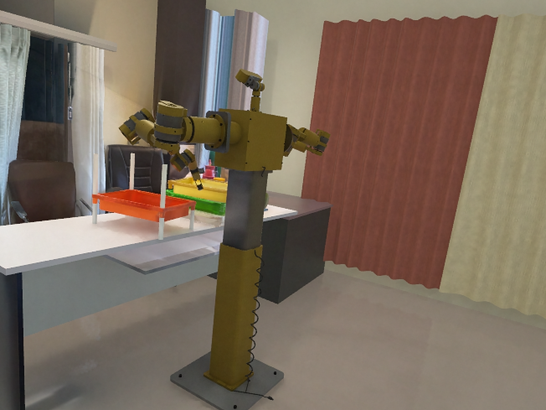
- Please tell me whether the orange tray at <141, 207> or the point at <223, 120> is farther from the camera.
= orange tray at <141, 207>
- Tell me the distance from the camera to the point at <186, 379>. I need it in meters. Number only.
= 1.98
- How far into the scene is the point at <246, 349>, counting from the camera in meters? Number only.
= 2.00
